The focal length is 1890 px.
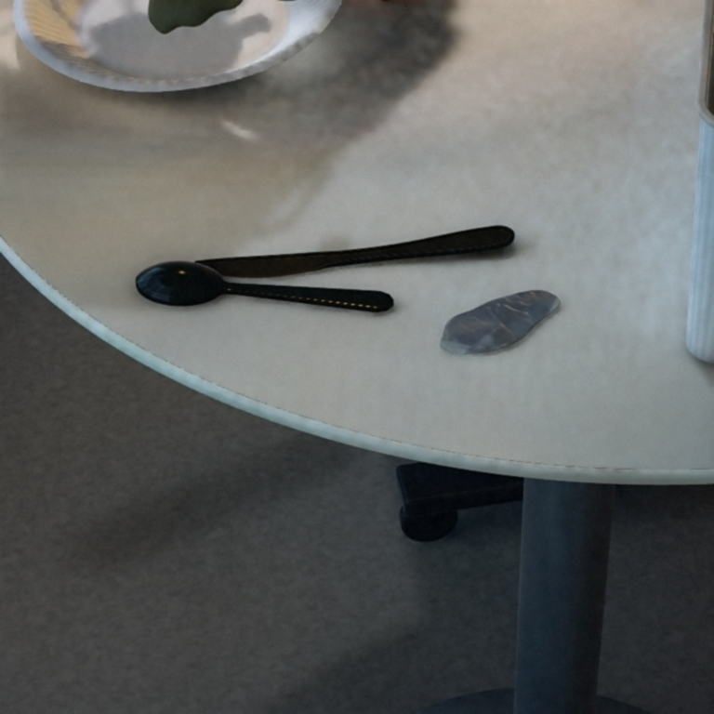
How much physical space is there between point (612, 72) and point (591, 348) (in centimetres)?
27.6

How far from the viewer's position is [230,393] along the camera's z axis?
3.360 feet

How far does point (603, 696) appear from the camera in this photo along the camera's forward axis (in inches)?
87.48

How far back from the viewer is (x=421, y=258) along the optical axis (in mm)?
1106

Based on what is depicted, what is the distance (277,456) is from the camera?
255.1cm

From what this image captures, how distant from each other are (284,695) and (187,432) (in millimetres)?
480

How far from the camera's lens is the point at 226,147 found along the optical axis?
1.196 metres

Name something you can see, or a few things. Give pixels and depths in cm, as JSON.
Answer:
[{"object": "black spoon", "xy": [174, 275], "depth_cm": 108.0}, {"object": "black plastic knife", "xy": [292, 264], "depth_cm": 110.2}]

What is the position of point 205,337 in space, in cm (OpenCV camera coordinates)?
(-8.4, -1.1, 105.9)

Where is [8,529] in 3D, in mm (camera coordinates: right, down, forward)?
(-453, 225, 2466)

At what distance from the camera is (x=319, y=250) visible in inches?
43.88

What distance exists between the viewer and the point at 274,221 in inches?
44.75

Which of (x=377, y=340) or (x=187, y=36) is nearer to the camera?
(x=377, y=340)

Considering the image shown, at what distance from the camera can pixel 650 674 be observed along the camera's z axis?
2252 mm

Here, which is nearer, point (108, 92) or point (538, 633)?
point (108, 92)

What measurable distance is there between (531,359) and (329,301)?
12.1cm

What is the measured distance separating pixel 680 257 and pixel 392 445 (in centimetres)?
22.7

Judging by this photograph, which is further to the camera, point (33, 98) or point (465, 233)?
point (33, 98)
